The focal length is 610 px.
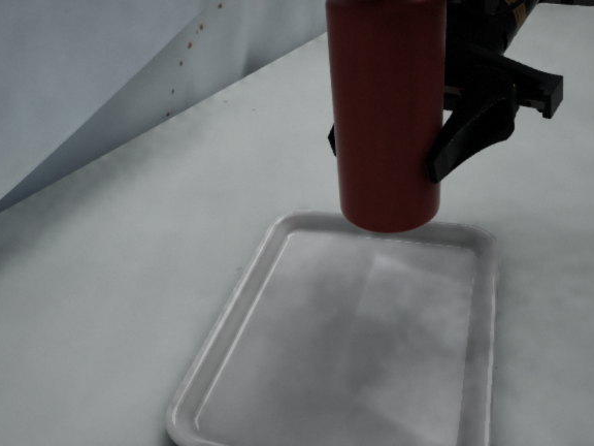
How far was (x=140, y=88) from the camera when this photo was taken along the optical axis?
737mm

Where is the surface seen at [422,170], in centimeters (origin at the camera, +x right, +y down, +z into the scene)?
(7.9, -3.3, 39.2)

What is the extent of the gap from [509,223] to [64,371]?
0.38 m

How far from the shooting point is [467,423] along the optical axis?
14.48 inches

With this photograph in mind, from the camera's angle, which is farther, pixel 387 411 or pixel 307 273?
pixel 307 273

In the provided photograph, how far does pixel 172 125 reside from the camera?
774 millimetres

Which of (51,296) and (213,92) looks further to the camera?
(213,92)

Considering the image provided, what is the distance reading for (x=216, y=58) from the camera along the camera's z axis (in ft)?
2.72

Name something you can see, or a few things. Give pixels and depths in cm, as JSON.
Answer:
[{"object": "red sauce bottle", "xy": [395, 71], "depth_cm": 35.0}]

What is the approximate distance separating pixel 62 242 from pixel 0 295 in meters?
0.08

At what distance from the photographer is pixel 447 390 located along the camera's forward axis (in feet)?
1.29

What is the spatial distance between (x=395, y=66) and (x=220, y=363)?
22.8 cm

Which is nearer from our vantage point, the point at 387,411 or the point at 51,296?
the point at 387,411

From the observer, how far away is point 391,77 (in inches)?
13.86

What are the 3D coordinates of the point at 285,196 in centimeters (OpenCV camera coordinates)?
(-1.2, -2.6, 60.8)

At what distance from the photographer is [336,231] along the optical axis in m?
0.54

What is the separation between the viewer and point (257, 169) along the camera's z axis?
2.160 feet

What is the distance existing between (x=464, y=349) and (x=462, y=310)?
0.128 feet
